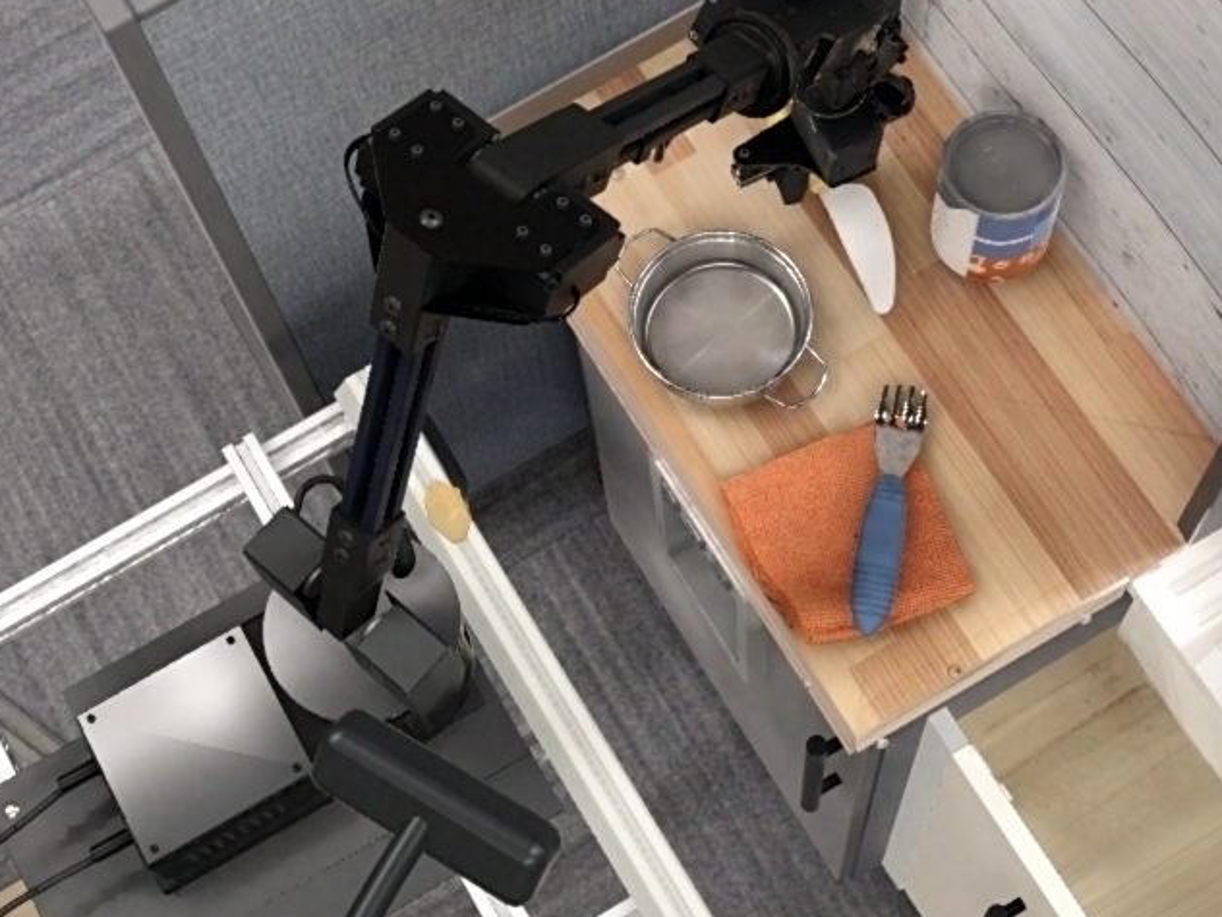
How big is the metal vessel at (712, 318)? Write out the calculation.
Actual span ~ 9.7 cm
Opposite edges: (628, 318), (813, 318)
Span in pixels = 813 - 628 = 185 px
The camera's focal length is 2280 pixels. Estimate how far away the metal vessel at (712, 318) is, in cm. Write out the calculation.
Distance from the camera = focal length * actual span / span in pixels = 2280 * 9.7 / 185 = 119.5 cm
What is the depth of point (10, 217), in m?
1.989
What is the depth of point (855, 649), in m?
1.159
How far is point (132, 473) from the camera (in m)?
1.888
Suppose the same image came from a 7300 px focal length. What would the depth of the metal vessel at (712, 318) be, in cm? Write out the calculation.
Distance from the camera = focal length * actual span / span in pixels = 7300 * 9.7 / 185 = 382.8 cm
